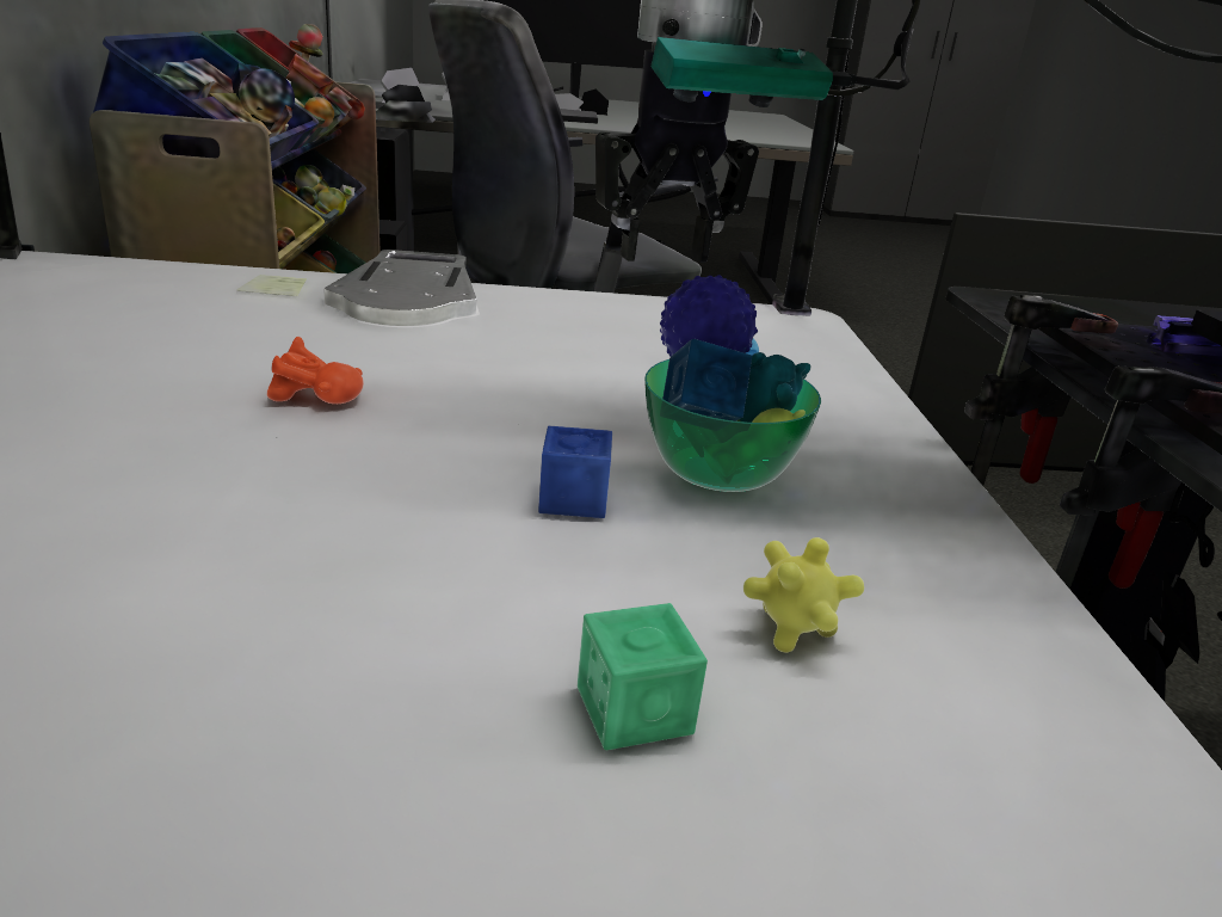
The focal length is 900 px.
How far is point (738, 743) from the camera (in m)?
0.50
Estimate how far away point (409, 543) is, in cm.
65.7
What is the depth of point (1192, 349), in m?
0.83
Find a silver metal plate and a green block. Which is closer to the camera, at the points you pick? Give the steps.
Silver metal plate: pixel (434, 287), depth ≈ 116.6 cm
Green block: pixel (648, 668), depth ≈ 47.2 cm
Comparison: 47.2 < 116.6
Answer: green block
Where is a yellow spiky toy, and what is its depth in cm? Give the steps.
Position in the image: (797, 591)
Opposite edges: (767, 560), (836, 631)
Span in pixels = sqrt((836 - 767)^2 + (631 - 560)^2) = 99 px
Actual span ≈ 6.5 cm
Distance = focal length * actual span / span in pixels = 900 * 6.5 / 99 = 59.1 cm
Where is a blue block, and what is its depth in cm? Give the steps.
Position in the image: (575, 492)
Opposite edges: (571, 515), (578, 427)
Span in pixels = sqrt((578 - 571)^2 + (515 - 427)^2) = 88 px
Actual span ≈ 7.3 cm
Distance = focal length * actual span / span in pixels = 900 * 7.3 / 88 = 74.7 cm
